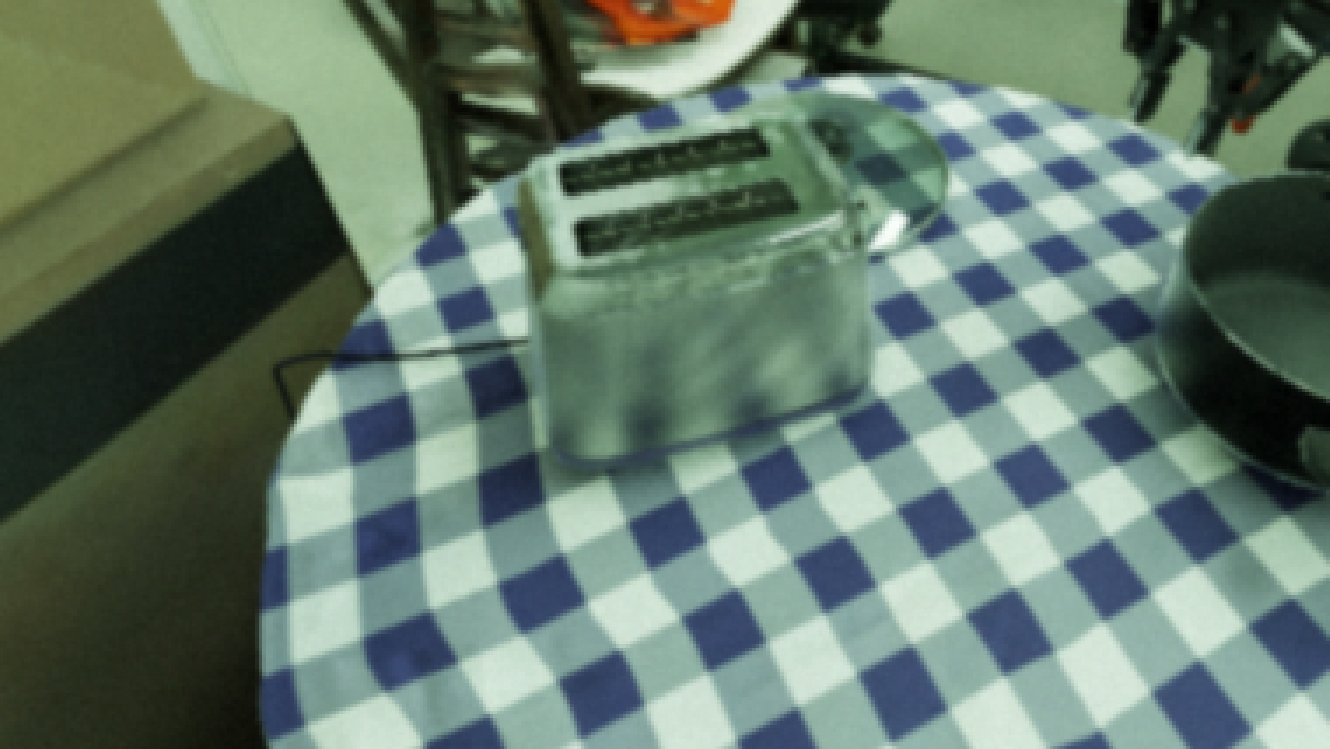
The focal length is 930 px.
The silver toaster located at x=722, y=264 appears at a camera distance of 550 mm.
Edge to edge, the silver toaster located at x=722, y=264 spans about 212 mm.
